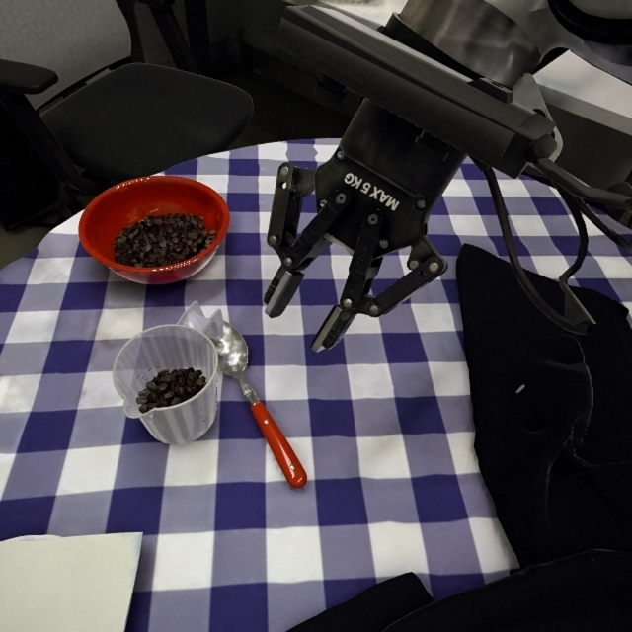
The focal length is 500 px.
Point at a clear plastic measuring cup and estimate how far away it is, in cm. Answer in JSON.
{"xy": [128, 362], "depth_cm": 42.8}
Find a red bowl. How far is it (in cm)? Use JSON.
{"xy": [175, 190], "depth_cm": 61.9}
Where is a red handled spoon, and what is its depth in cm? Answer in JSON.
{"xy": [291, 471], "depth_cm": 43.7}
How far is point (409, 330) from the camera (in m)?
0.558
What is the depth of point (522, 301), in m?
0.578
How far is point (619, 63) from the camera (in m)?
0.249
